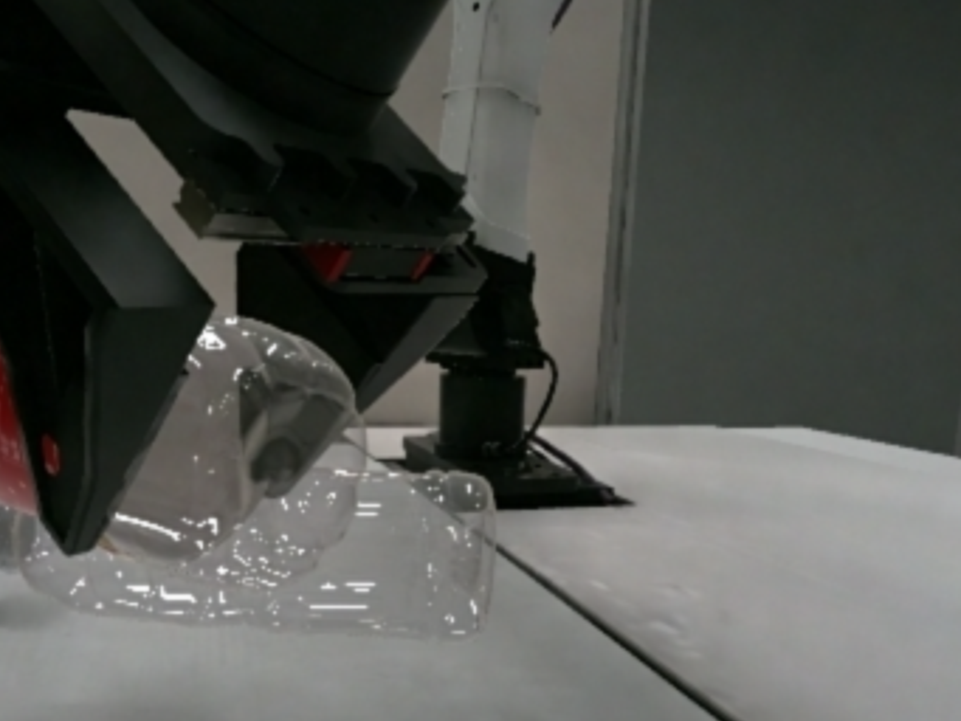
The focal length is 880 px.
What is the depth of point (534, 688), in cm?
29.8
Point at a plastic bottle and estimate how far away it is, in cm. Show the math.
Location: (294, 468)
Endpoints: (194, 585), (313, 346)
Apparent size = √((313 − 194)² + (585 − 346)²) = 267 px
True size ≈ 6.0 cm
Depth = focal length × true size / apparent size = 880 × 6.0 / 267 = 19.8 cm
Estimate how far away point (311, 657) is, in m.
0.316
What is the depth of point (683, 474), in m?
0.715
